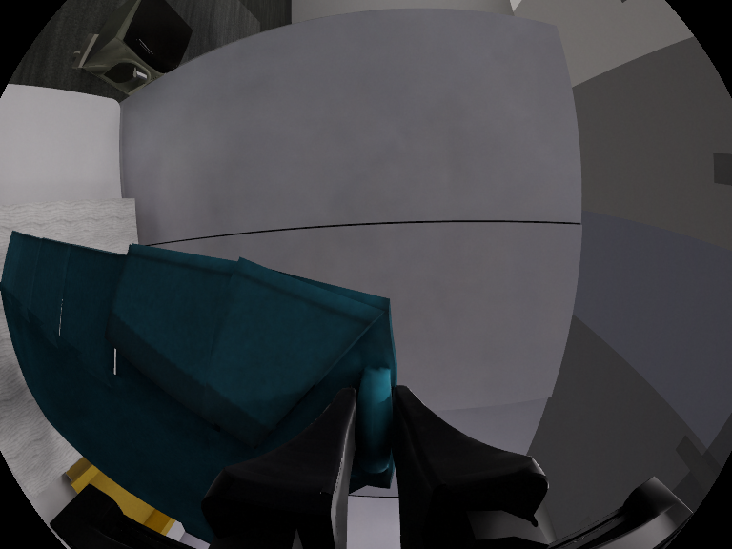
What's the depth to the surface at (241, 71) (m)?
roughly 0.394 metres
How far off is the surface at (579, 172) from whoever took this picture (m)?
roughly 0.385 metres
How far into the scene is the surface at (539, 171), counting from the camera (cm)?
roughly 39.7 centimetres
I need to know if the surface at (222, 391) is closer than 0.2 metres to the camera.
yes
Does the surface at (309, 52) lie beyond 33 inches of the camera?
no
